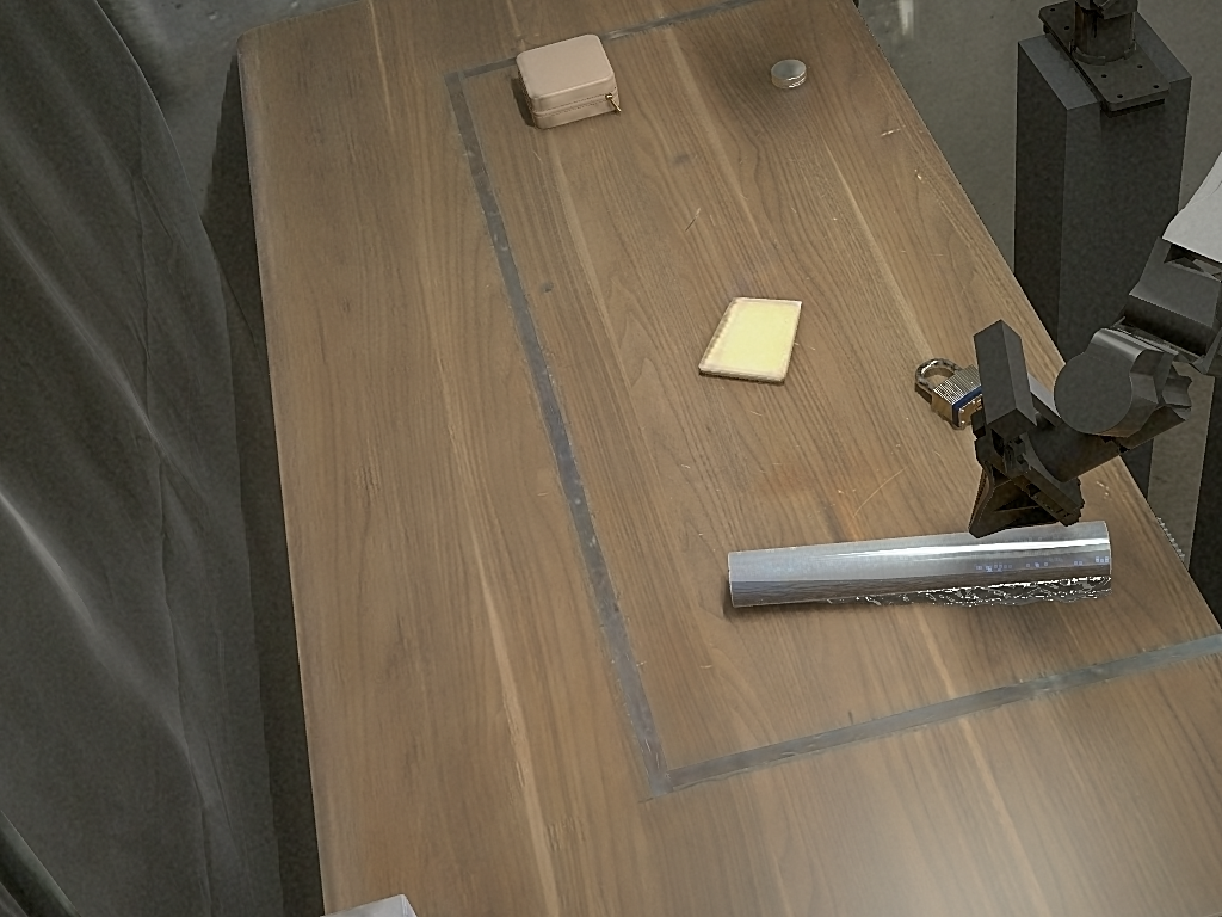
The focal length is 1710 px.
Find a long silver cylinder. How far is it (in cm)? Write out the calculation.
Location: (1086, 546)
Edge pixels: (730, 591), (1110, 559)
Size in the image = √((1110 − 730)² + (591 − 559)²) = 381 px
Physical size ≈ 30.7 cm
Depth = focal length × physical size ÷ size in the image = 1710 × 30.7 ÷ 381 = 137.8 cm
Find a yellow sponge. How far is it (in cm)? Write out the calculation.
Location: (740, 350)
Edge pixels: (715, 331), (793, 343)
Size in the image = √((793 − 715)² + (343 − 331)²) = 79 px
Physical size ≈ 7.8 cm
Depth = focal length × physical size ÷ size in the image = 1710 × 7.8 ÷ 79 = 168.8 cm
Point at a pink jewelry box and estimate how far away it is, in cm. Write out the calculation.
Location: (563, 88)
Edge pixels: (524, 93), (613, 70)
Size in the image = √((613 − 524)² + (93 − 70)²) = 92 px
Physical size ≈ 10.4 cm
Depth = focal length × physical size ÷ size in the image = 1710 × 10.4 ÷ 92 = 193.3 cm
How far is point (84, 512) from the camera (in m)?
1.39
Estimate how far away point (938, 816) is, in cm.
128.1
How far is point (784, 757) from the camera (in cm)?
133.7
